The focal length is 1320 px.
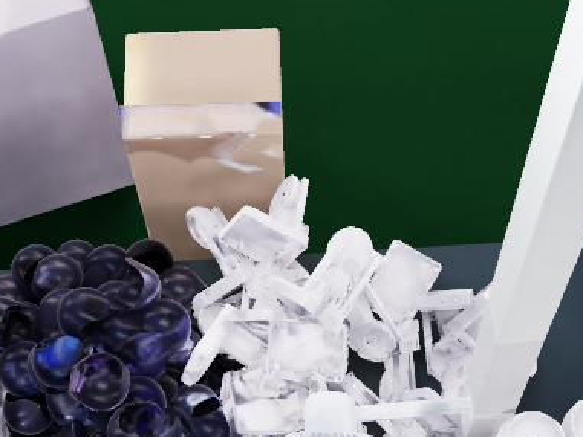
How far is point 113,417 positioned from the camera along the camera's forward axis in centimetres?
226.6

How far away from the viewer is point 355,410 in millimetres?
2141

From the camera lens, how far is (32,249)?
252.2 cm

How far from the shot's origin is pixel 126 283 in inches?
96.49

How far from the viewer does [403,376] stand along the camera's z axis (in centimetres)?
248.4

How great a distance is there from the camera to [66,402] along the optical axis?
93.22 inches

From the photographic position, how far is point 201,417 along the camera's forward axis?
2.38 m

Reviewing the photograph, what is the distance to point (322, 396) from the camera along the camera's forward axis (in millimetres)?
2119

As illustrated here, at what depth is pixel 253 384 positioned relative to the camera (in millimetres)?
2417

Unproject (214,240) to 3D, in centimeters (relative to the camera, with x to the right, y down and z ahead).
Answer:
(-14.6, 4.2, 251.2)

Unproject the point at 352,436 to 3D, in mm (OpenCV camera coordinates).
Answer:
(93, 335, 2058)

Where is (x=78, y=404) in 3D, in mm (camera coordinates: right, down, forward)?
(-383, 334, 2371)
